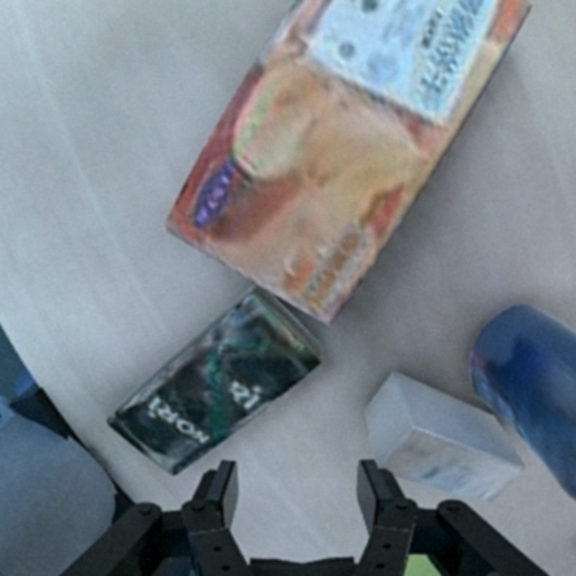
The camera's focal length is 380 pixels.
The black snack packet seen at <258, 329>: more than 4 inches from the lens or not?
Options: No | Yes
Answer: Yes
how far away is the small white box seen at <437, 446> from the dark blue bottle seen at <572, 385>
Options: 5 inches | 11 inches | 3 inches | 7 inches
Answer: 3 inches
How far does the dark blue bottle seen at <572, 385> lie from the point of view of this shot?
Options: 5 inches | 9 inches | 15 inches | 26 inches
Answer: 5 inches
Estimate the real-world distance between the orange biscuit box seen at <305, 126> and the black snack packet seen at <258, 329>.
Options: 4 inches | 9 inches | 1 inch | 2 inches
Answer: 4 inches
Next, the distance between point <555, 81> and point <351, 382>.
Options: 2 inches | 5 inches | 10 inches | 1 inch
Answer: 10 inches
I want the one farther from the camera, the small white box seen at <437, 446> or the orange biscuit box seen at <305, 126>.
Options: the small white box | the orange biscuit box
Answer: the small white box
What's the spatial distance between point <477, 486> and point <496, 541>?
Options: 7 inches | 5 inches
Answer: 5 inches
